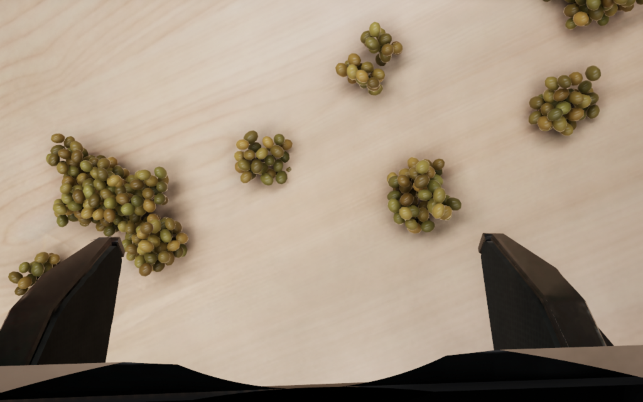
fingertips to point 225,193 along approach axis: 0.062 meters
sideways offset of point 53,24 from fingertips: left 0.105 meters
TCP approach distance point 53,24: 0.121 meters
point 363,272 left or right of hand: right
point 225,193 left-right relation to gripper: left
forward reach from the jaw tips to point 363,272: 0.035 meters
